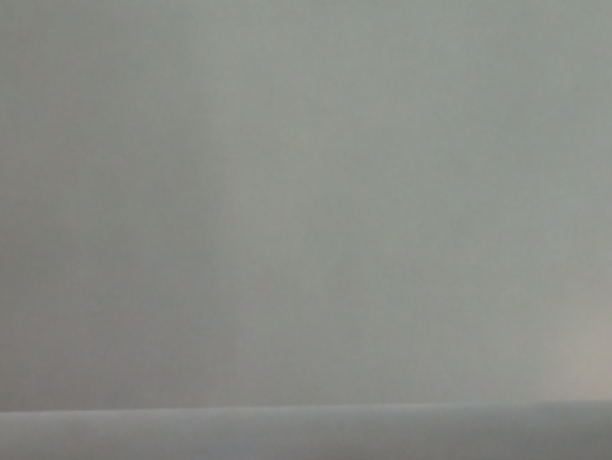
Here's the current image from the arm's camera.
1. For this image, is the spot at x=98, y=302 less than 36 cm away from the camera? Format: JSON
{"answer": true}
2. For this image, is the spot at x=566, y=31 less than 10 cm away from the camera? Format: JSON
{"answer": false}
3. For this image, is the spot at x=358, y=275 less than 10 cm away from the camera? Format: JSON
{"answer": false}
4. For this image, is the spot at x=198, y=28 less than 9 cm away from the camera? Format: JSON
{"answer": false}
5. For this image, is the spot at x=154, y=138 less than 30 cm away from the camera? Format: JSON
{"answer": true}
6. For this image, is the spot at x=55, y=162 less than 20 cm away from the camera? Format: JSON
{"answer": true}
